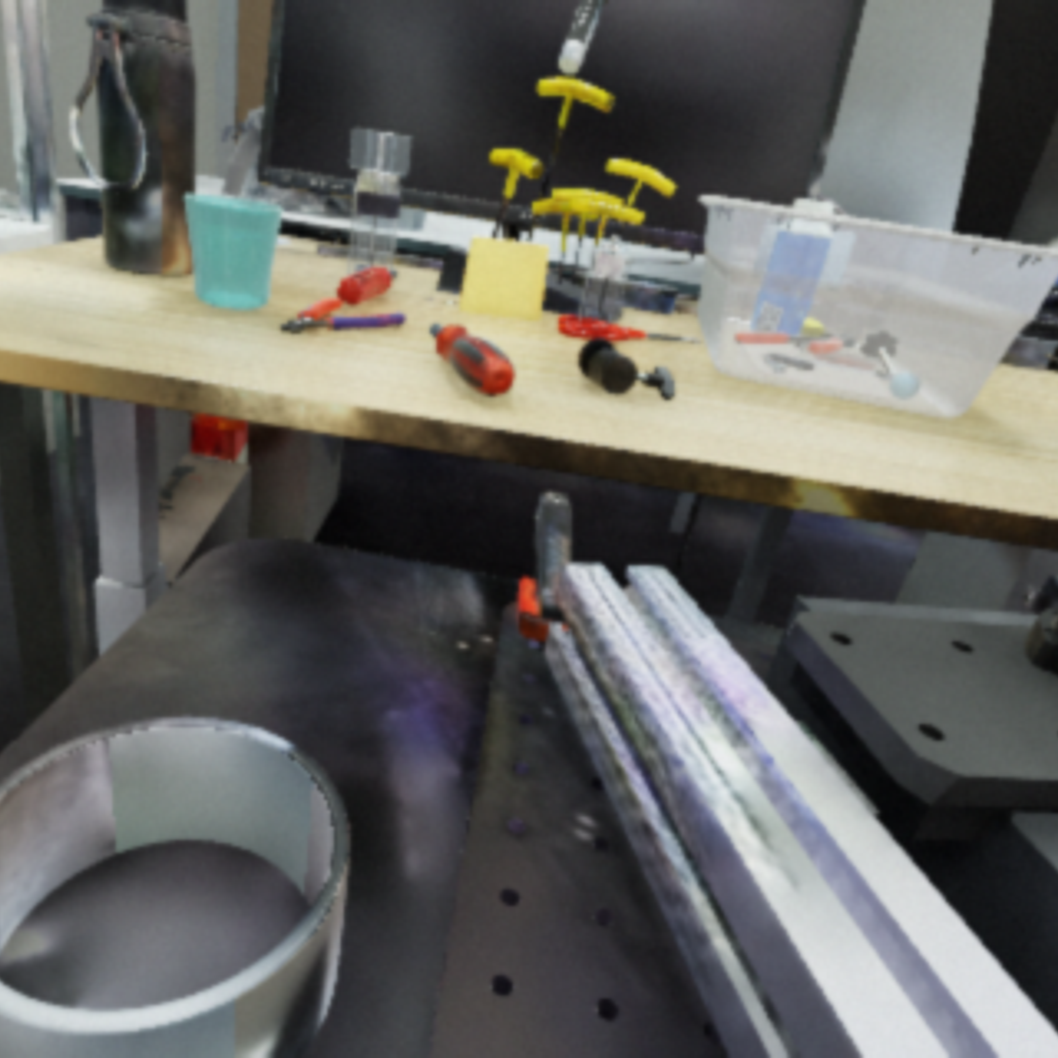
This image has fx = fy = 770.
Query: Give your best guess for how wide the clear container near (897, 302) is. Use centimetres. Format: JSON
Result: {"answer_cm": 14.5}
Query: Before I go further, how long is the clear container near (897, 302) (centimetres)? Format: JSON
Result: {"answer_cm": 26.2}
